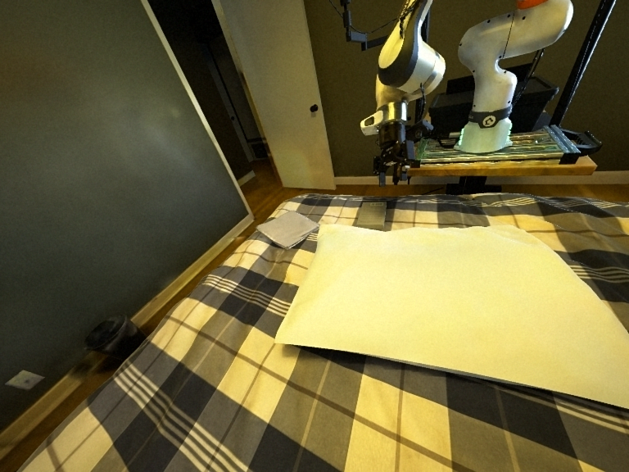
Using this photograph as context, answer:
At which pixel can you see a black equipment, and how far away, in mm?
(456,85), 1137 mm

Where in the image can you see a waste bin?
(114, 342)

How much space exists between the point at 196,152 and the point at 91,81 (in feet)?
2.200

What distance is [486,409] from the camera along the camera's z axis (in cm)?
35.0

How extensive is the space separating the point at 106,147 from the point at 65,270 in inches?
30.88

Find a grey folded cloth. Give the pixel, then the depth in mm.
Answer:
[282, 233], 854 mm

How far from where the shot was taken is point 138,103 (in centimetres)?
140.5

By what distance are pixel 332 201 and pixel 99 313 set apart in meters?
1.695

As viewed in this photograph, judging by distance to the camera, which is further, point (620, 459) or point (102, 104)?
point (102, 104)

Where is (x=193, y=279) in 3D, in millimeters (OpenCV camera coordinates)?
(-1088, 387, 1832)

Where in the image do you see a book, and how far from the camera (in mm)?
[377, 214], 839 mm

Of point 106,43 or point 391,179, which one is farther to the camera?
point 391,179

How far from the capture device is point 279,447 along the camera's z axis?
0.365 m

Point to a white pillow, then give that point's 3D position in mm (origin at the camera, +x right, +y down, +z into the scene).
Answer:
(570, 343), at (435, 183, 346)

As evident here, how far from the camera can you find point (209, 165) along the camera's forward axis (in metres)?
1.902

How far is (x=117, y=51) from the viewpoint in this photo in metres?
1.290

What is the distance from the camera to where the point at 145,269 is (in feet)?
5.060

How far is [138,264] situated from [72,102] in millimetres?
1032

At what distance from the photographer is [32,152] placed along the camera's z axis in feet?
3.460

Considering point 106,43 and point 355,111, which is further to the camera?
point 355,111

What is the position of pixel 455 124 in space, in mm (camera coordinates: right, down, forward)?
(698, -548, 1005)

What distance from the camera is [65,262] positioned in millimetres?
1193
